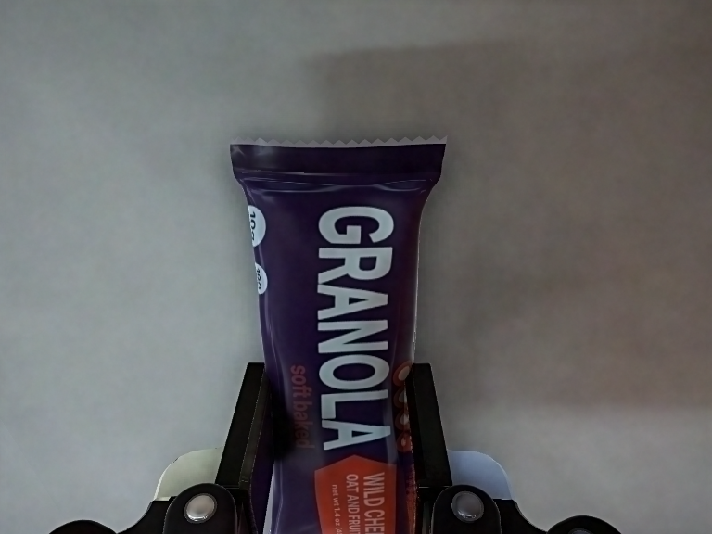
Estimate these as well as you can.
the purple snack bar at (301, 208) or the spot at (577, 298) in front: the purple snack bar at (301, 208)
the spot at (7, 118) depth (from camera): 13.2 centimetres
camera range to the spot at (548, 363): 15.3 centimetres
